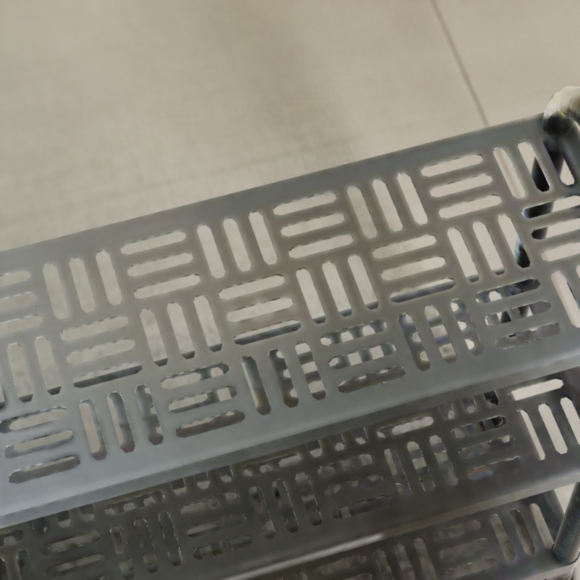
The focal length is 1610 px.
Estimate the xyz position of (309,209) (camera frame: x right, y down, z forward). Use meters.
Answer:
(0.014, -0.059, 1.184)

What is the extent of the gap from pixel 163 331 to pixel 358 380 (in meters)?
0.269

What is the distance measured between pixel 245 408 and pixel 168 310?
0.611 metres

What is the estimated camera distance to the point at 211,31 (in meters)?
1.897

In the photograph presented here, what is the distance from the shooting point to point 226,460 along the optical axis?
1090 millimetres

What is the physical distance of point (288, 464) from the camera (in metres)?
1.605

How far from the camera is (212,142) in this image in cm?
181.2

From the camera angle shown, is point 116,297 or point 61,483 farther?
point 116,297

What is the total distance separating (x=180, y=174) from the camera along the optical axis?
1.789 m

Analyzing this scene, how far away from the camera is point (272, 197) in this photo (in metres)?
1.189

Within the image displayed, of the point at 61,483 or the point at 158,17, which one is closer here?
the point at 61,483

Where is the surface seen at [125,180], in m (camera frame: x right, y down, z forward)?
(-0.182, -0.122, 1.786)

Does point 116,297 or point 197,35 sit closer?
point 116,297

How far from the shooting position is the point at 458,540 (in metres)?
1.505

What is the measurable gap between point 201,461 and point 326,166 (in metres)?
0.765

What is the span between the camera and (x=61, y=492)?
41.99 inches

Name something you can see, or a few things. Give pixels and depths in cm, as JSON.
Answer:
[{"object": "grey shoe rack", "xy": [441, 386], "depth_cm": 110.6}]

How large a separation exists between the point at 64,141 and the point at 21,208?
9.9cm
